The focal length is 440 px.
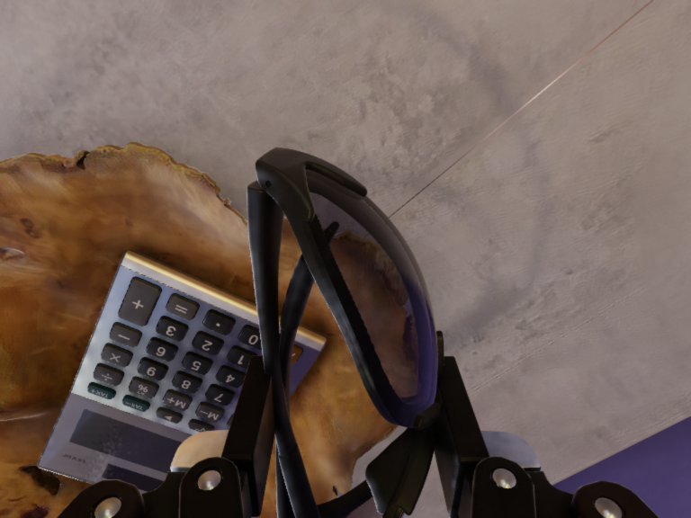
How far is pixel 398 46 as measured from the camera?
0.589 ft

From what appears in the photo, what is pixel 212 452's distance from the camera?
0.101 m

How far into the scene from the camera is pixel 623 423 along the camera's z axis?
0.884ft

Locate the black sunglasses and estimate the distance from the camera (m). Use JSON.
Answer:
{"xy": [334, 235], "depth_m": 0.089}

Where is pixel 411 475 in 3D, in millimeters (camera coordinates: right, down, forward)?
(17, 56, 114)

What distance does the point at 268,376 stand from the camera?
12.0 cm

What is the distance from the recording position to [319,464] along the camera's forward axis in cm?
23.5

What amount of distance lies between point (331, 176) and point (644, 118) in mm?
167

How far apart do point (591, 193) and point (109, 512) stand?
217 mm

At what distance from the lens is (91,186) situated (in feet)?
0.524

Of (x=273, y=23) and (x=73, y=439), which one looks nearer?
(x=273, y=23)

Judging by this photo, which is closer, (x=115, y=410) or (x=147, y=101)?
(x=147, y=101)

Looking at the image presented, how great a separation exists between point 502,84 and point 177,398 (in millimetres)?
213

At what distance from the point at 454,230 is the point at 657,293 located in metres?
0.115

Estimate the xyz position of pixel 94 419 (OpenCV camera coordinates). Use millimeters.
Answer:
(-130, 83, 226)

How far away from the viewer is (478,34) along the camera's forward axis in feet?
0.582

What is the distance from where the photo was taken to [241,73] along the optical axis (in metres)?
0.185

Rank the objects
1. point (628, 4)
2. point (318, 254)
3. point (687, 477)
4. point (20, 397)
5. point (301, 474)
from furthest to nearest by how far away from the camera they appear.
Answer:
1. point (687, 477)
2. point (20, 397)
3. point (628, 4)
4. point (301, 474)
5. point (318, 254)
